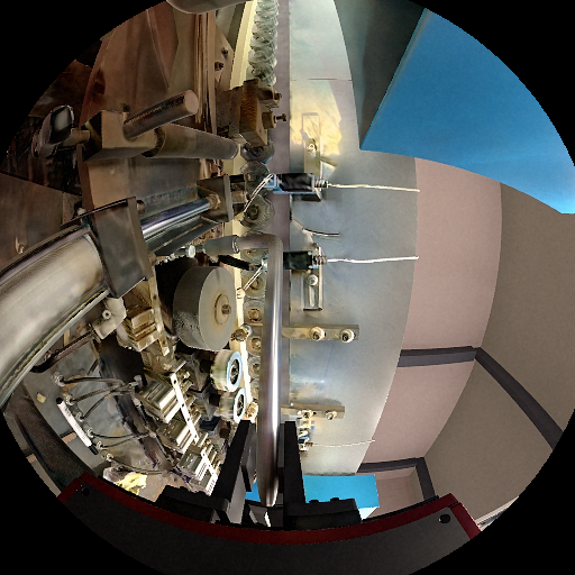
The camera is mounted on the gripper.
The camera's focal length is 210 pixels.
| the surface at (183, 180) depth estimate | 215 mm |
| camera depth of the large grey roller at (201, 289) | 247 mm |
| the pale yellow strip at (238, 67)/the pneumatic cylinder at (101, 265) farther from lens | The pale yellow strip |
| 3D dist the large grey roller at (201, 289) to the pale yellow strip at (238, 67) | 424 mm |
